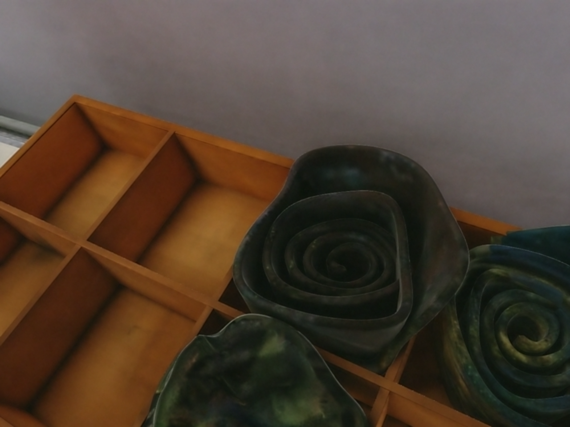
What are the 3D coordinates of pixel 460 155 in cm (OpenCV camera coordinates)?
(8.9, -2.9, 23.5)

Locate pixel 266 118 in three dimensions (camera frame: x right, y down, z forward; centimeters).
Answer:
(-1.1, -5.8, 28.2)

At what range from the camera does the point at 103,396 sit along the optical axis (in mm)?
243

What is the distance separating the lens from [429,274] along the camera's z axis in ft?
0.640

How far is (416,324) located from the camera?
0.175 metres

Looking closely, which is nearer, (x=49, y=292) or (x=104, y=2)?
(x=49, y=292)

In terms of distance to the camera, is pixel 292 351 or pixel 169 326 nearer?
pixel 292 351

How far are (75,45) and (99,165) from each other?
8.2 cm

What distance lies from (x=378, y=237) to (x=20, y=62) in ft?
1.041

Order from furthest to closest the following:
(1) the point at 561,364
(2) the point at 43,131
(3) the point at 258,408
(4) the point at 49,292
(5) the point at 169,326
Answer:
(2) the point at 43,131 → (5) the point at 169,326 → (4) the point at 49,292 → (1) the point at 561,364 → (3) the point at 258,408

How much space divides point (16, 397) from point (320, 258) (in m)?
0.170

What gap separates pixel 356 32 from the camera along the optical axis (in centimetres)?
20.3

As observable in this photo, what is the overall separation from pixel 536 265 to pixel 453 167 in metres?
0.073

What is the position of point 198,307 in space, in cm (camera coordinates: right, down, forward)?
(-4.2, 4.5, 22.5)

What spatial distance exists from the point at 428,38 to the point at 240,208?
0.154 meters

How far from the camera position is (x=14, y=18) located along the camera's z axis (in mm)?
315

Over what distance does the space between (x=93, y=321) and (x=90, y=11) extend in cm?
18.1

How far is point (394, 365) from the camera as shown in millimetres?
186

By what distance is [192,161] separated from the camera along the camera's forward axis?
0.300 metres

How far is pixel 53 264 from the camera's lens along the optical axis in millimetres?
294

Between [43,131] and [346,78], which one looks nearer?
[346,78]

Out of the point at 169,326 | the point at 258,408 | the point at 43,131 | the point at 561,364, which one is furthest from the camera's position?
the point at 43,131

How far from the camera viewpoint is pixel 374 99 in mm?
230
